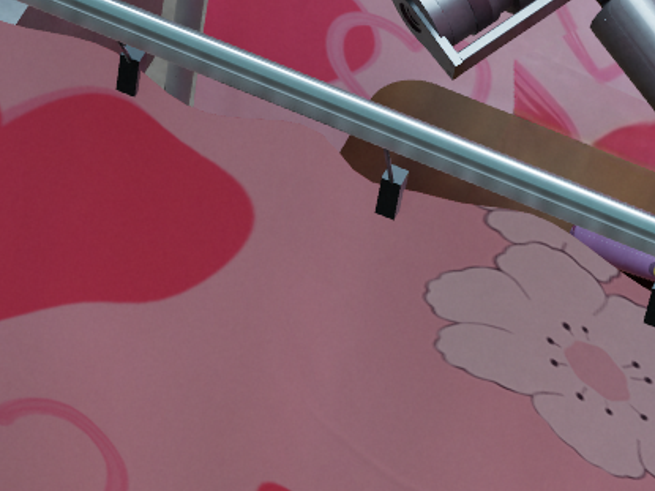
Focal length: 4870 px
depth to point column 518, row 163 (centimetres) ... 221
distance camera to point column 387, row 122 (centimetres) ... 222
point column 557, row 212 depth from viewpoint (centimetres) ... 220
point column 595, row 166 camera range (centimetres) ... 373
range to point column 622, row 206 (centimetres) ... 220
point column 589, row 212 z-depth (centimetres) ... 220
